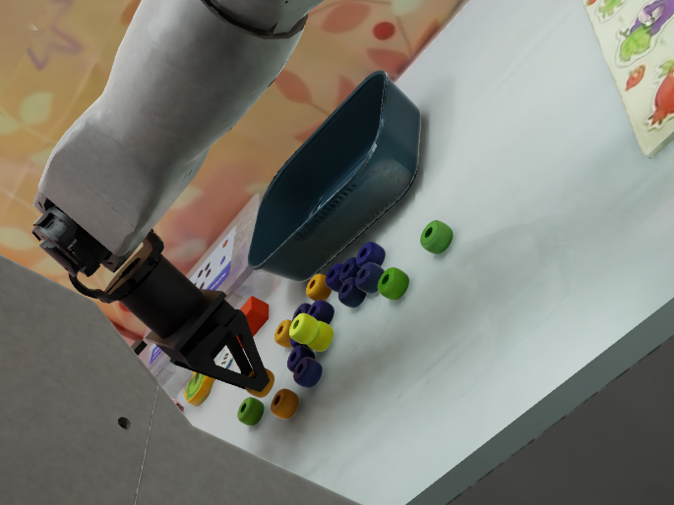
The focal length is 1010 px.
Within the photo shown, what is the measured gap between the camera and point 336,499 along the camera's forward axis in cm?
62.2

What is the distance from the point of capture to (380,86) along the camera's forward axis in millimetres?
1073

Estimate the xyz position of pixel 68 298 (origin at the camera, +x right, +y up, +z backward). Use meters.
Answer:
(-0.158, -0.027, -0.597)

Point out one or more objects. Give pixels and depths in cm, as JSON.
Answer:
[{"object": "dark blue storage tray", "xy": [345, 150], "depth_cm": 113.9}]

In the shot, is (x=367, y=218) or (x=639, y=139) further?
(x=367, y=218)

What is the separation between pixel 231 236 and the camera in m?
1.265

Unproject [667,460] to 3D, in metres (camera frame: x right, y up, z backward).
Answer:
(0.230, -0.145, -0.692)

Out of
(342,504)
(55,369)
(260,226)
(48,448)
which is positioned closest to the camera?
(48,448)

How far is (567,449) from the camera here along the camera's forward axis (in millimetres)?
688

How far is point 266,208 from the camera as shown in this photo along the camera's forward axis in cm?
117.3

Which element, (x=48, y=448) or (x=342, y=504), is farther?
(x=342, y=504)

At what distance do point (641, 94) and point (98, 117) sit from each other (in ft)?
1.307

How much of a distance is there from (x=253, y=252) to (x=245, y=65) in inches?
18.51

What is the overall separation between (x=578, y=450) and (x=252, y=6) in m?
0.369

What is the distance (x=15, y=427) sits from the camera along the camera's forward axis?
512mm

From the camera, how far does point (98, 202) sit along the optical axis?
80.1cm

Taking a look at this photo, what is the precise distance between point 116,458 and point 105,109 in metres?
0.304

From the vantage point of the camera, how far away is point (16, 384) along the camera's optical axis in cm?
53.1
